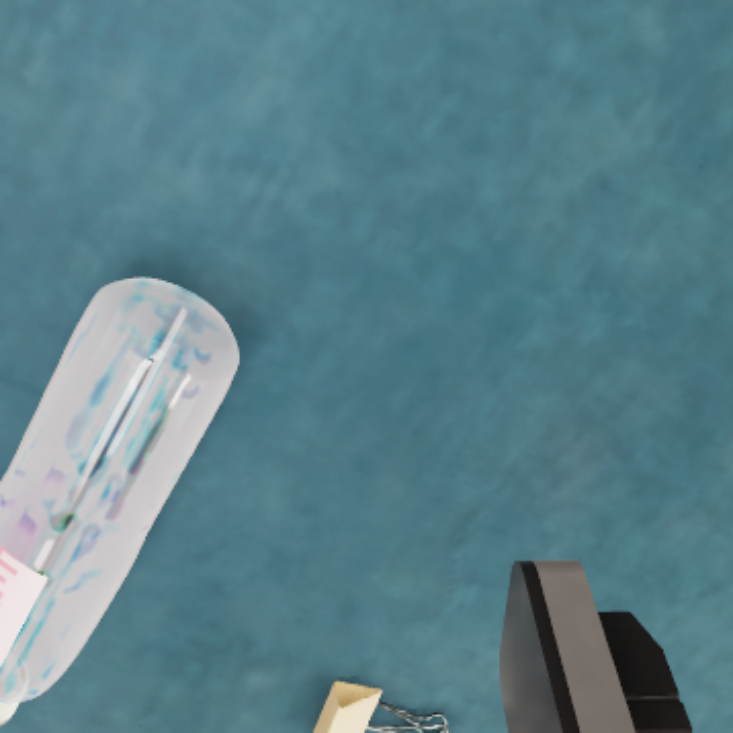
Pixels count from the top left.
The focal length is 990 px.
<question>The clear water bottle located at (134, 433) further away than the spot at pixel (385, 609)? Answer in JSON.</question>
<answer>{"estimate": false}</answer>
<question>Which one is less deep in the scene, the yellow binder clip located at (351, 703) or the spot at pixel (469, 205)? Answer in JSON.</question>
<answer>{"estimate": "spot at pixel (469, 205)"}</answer>
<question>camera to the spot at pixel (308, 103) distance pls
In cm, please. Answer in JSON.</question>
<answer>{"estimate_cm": 30.4}</answer>
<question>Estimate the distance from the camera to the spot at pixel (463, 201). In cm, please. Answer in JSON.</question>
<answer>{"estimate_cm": 32.5}</answer>
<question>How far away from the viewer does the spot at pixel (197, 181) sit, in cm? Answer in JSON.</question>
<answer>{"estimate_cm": 31.3}</answer>
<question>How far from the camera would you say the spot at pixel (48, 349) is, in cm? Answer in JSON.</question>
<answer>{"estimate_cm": 33.8}</answer>
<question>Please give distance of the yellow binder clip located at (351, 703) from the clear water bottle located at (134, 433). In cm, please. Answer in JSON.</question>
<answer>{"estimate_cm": 19.7}</answer>
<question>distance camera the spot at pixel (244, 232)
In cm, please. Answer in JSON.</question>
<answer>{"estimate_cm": 32.3}</answer>
